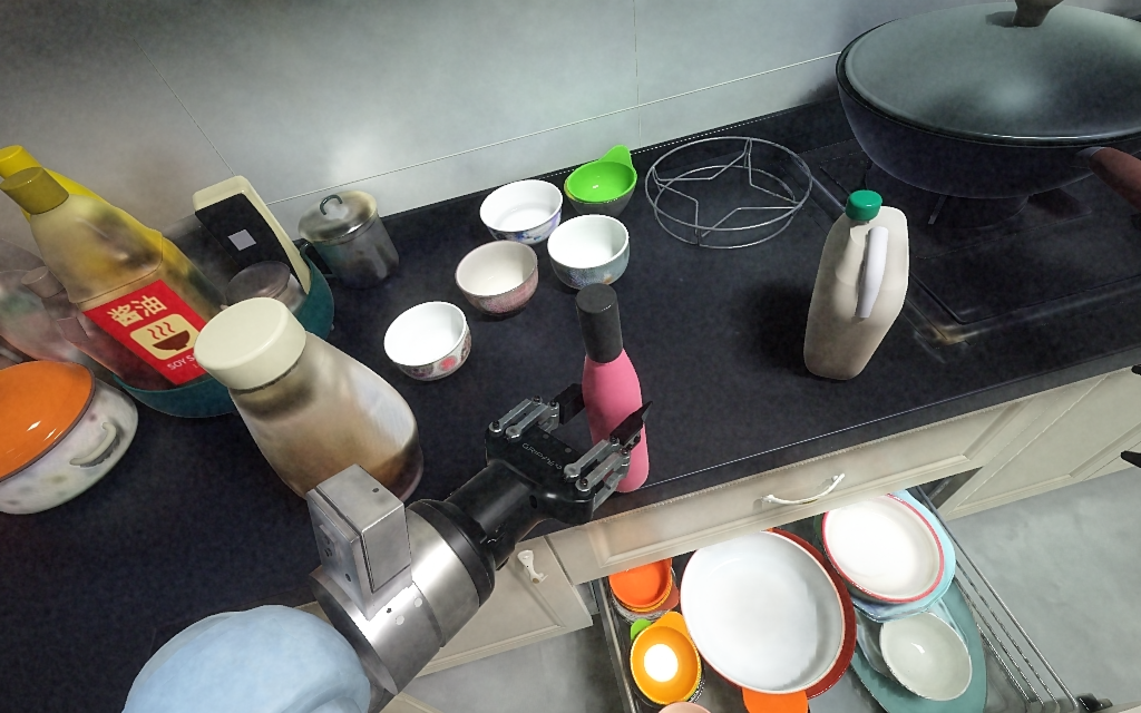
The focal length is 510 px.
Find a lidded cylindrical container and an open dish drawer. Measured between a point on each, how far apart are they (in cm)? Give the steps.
Lidded cylindrical container: at (332, 222), depth ≈ 70.9 cm
Open dish drawer: at (1004, 683), depth ≈ 81.3 cm
Difference across the image ≈ 125.1 cm
Depth difference = 81.3 - 70.9 = 10.4 cm
Distance = sqrt(difference across the image^2 + depth difference^2) = sqrt(125.1^2 + 10.4^2) = 125.5 cm
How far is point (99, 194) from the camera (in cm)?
70.3
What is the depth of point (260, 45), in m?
0.62
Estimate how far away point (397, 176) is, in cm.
78.0
